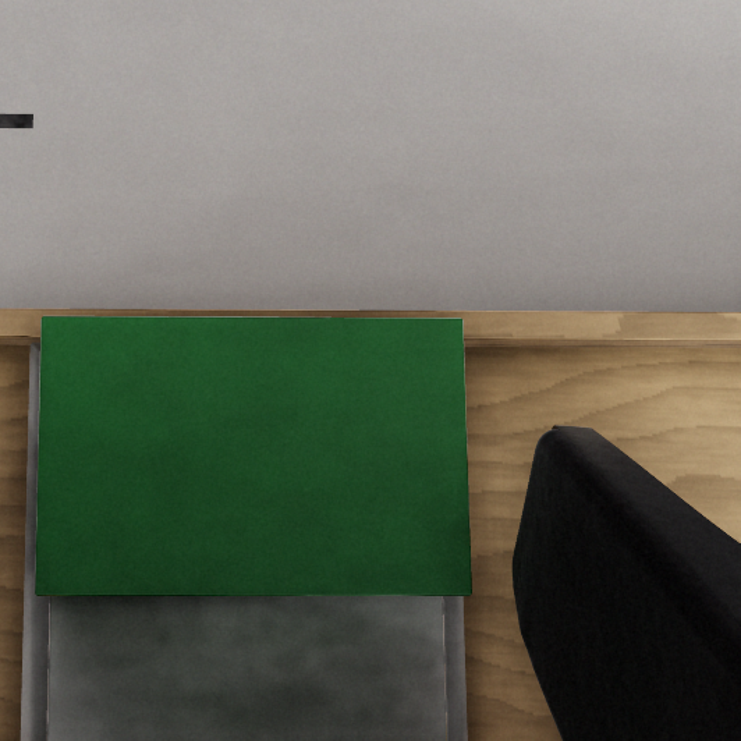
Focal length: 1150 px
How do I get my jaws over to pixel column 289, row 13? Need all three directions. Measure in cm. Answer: 1.4 cm right, 3.0 cm up, 10.2 cm forward
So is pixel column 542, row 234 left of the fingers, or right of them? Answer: right
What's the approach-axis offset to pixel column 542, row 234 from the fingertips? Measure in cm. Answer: 7.8 cm
